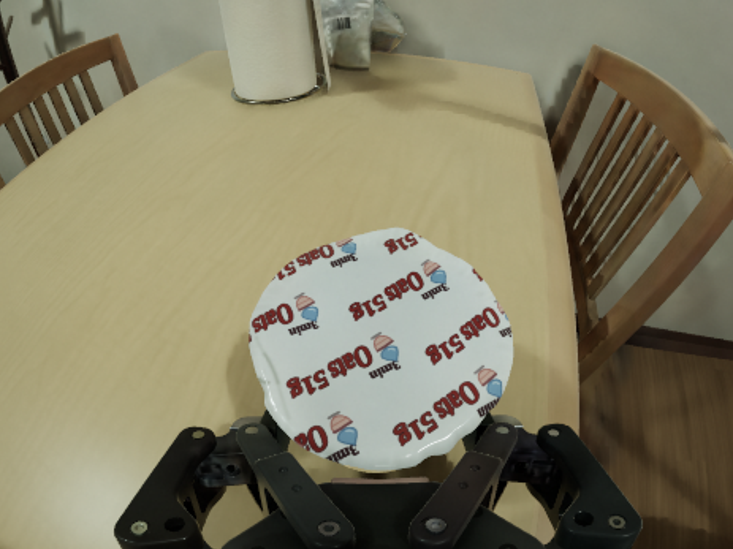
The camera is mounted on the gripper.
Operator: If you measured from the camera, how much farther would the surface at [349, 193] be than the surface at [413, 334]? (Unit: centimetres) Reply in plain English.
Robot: 21.8 centimetres, approximately.
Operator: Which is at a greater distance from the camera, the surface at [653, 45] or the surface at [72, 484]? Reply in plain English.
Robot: The surface at [653, 45] is further away.
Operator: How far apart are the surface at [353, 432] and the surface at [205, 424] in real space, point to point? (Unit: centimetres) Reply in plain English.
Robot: Somewhere around 13.3 centimetres.
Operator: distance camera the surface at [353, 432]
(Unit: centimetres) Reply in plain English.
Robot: Maybe 11.9 centimetres.
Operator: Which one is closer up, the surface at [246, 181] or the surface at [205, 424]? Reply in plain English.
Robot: I'd say the surface at [205, 424].
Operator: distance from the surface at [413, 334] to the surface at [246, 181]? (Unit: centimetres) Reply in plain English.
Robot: Best guess: 29.9 centimetres.
